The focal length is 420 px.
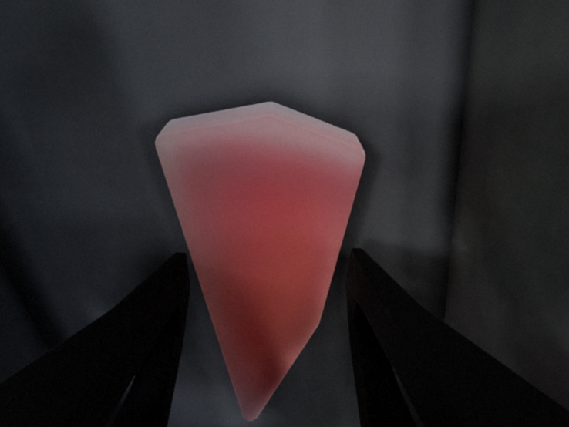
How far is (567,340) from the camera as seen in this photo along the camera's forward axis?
74mm

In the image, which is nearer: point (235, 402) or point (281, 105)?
point (281, 105)

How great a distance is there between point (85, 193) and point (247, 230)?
0.161 feet

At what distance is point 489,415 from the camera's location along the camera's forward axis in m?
0.05

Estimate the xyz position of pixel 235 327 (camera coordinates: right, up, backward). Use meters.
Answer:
(-0.014, -0.033, -0.120)

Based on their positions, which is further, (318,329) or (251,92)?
(318,329)

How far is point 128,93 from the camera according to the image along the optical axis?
10.4 cm

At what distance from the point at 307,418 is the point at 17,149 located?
13.9 cm

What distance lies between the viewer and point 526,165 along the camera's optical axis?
3.18 inches

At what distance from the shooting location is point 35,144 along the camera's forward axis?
11.0 cm

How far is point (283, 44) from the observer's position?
99mm

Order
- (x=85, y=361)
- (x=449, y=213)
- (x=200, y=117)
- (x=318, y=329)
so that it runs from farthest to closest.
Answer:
(x=318, y=329)
(x=449, y=213)
(x=200, y=117)
(x=85, y=361)

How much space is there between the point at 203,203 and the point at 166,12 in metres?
0.04

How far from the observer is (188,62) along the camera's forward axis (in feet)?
0.33

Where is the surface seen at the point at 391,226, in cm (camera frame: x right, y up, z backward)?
(3.2, -0.4, -12.4)

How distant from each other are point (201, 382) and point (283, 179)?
97mm

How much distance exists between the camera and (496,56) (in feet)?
0.29

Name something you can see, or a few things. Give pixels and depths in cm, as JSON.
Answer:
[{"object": "red wedge", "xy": [256, 278], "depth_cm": 11.1}]
